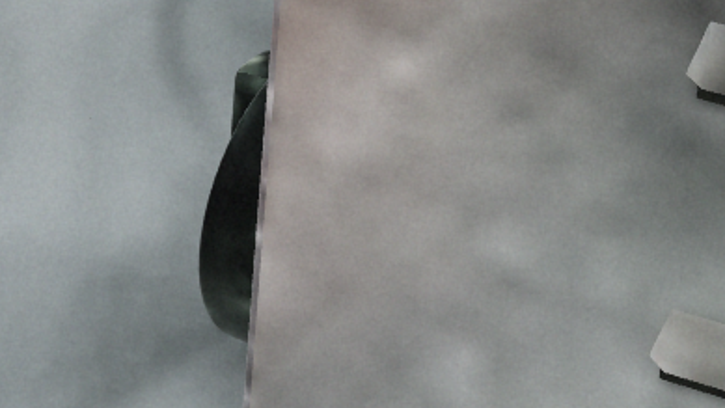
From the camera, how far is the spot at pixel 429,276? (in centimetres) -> 31.1
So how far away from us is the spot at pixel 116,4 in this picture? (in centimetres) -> 56.5
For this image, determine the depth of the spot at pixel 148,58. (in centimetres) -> 54.8
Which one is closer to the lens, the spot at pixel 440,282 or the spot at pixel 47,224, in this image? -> spot at pixel 440,282
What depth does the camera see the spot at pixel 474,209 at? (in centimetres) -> 30.5
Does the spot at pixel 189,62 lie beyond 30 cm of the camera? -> Yes
